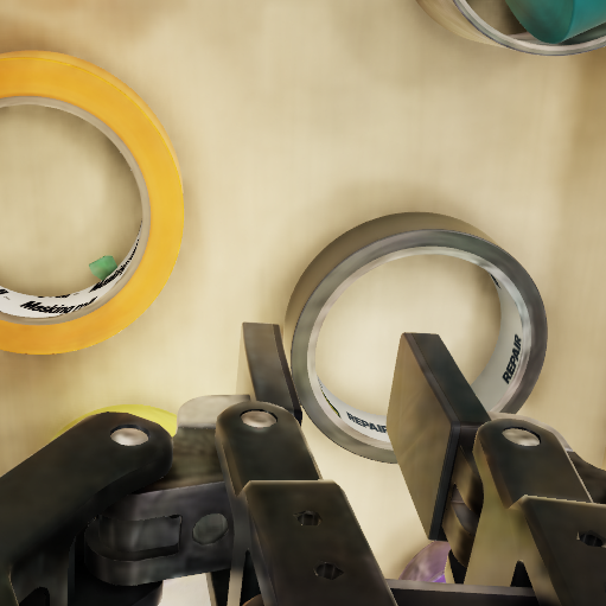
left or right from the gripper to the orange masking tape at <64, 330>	left
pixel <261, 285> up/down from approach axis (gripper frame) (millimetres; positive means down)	43
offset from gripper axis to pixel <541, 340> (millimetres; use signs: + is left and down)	-100, 55
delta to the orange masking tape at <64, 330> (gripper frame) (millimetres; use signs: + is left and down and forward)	75, 51, 143
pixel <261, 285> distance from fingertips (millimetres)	174
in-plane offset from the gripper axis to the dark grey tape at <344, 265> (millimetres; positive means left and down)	-26, 26
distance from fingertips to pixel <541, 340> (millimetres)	185
